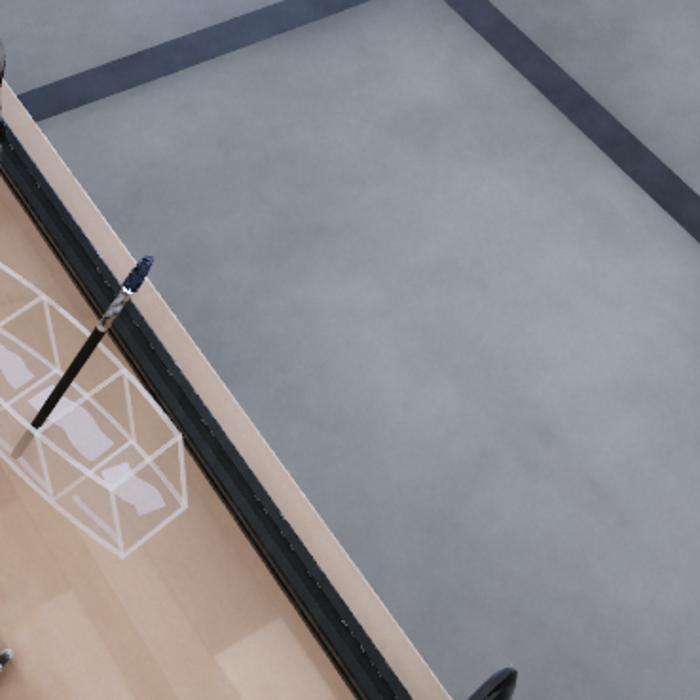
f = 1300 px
### Measure the straight-line distance from the point at (61, 224) to the clear plastic brush organizer near (97, 484). [cm] Roughly is fine. Say it as you would aloud.
twenty-four centimetres

### Is the separation between the clear plastic brush organizer near (97, 484) and the camera under 100 centimetres? Answer yes or no.
yes

### Looking at this photo, what's the depth of the point at (61, 224), in cm? Roughly is fine. Say it as you would aloud.
eighty-five centimetres

